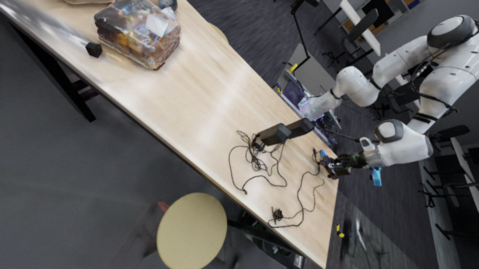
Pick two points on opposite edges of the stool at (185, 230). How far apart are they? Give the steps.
Real span ~ 33.2 cm
Edges: (157, 230), (226, 230)
Span in the image = 226 - 157 = 69 px
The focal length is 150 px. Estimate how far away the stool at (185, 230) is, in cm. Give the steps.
Depth = focal length * real span / span in the image = 150 * 33.2 / 69 = 72.2 cm
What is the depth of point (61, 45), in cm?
44.4
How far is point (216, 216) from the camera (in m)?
0.80
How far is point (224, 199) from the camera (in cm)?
150.5
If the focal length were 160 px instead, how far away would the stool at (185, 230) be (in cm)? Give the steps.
Depth = focal length * real span / span in the image = 160 * 33.2 / 69 = 77.0 cm
